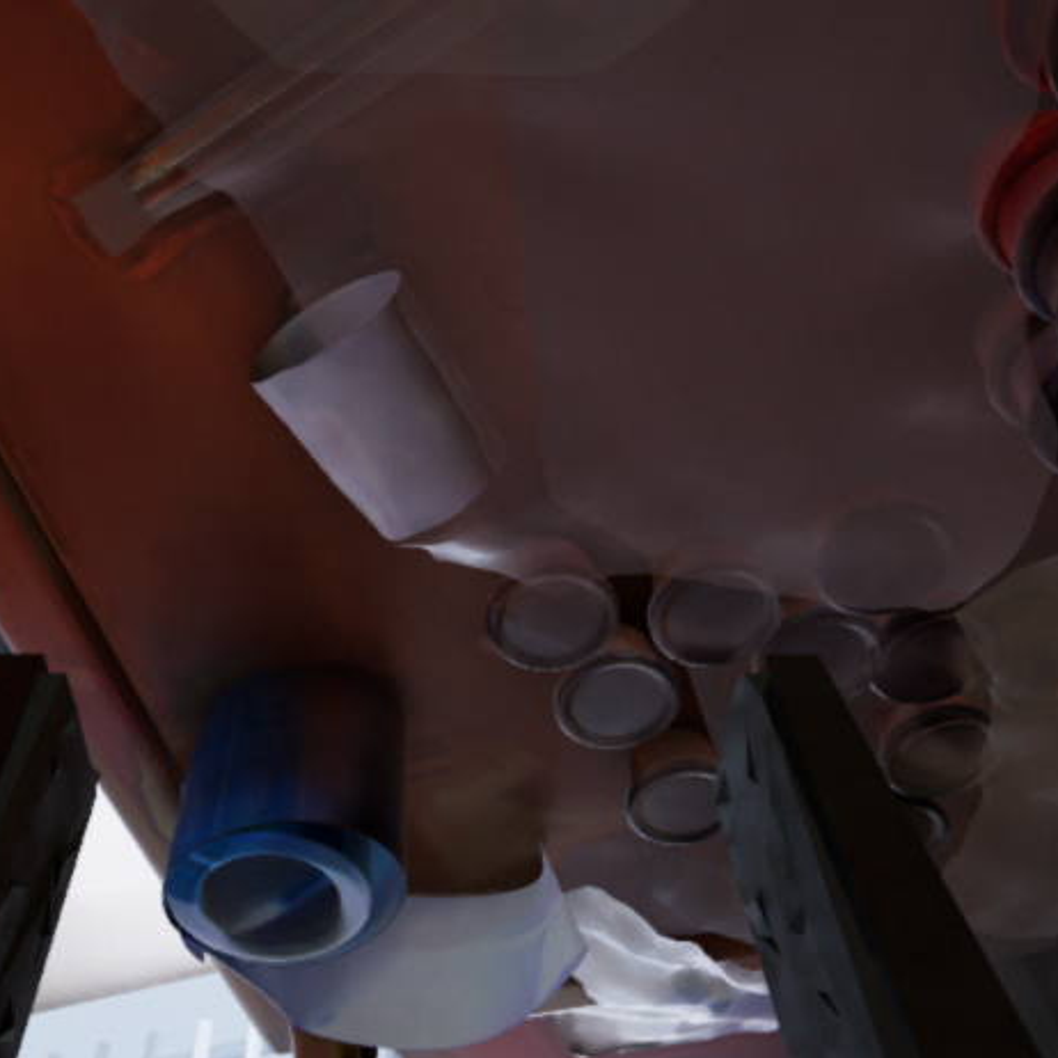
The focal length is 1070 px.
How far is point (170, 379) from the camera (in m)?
0.309
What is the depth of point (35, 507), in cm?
33.3
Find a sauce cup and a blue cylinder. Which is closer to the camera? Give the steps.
Sauce cup: at (614, 704), depth ≈ 35.0 cm
Blue cylinder: at (367, 974), depth ≈ 41.2 cm
Compare the depths: 35.0 < 41.2
Closer to the camera: sauce cup
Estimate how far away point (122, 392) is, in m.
0.311
